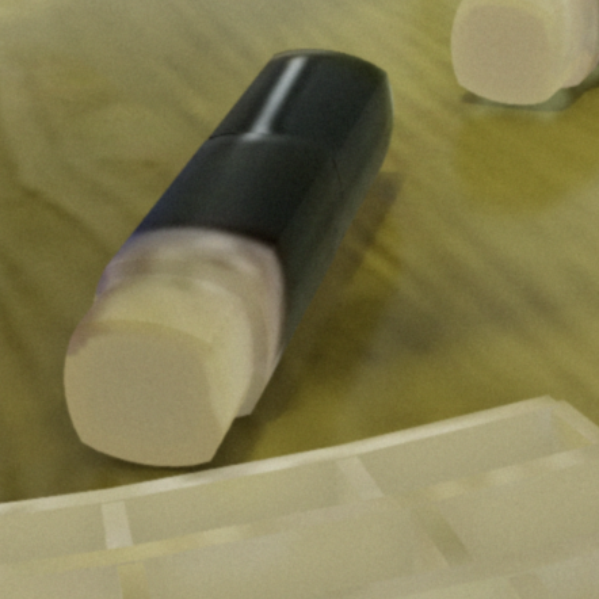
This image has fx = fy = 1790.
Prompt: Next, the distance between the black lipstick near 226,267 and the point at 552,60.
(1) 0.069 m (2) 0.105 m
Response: (2)

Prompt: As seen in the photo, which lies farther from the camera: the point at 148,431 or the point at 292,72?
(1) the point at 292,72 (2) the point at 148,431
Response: (1)

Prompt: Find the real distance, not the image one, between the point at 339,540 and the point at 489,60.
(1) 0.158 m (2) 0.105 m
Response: (1)

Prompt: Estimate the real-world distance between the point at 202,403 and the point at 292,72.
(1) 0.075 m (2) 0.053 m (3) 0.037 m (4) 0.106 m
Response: (1)

